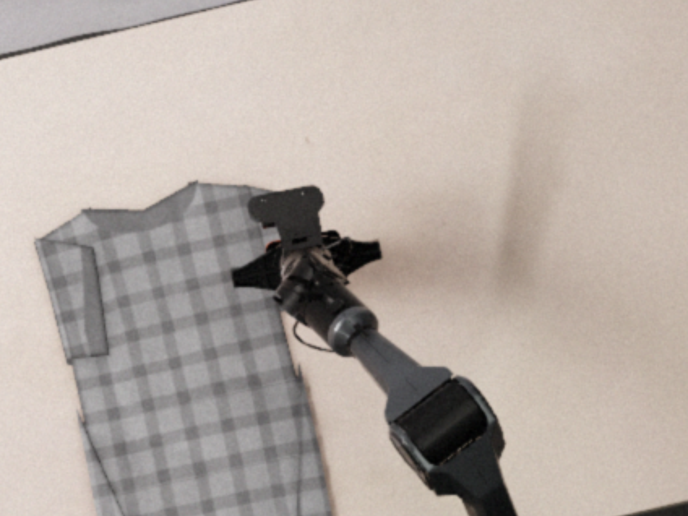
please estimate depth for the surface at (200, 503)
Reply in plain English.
14.7 feet.
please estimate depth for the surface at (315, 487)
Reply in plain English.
14.7 feet.
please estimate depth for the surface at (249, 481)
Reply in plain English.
14.7 feet.
